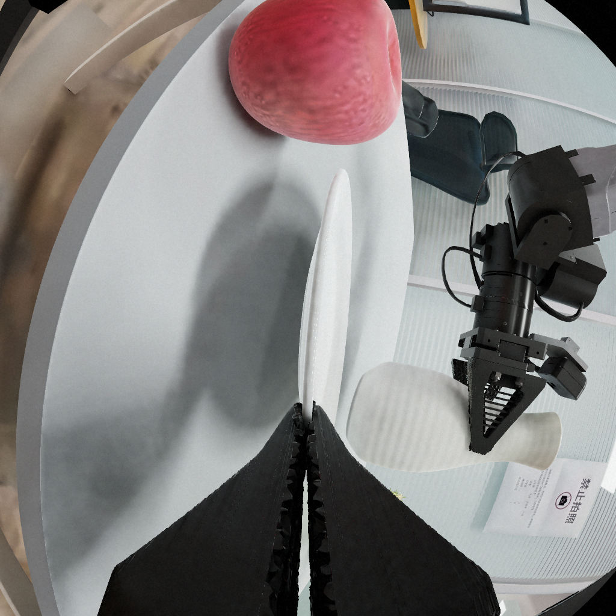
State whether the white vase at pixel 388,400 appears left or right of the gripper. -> Pretty sure it's right.
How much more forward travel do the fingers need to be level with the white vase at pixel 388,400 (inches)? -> The white vase at pixel 388,400 is 4.3 in ahead.
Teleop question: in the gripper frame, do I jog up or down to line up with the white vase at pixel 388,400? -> You'd move down.
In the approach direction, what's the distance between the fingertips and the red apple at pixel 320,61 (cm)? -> 1.6 cm.
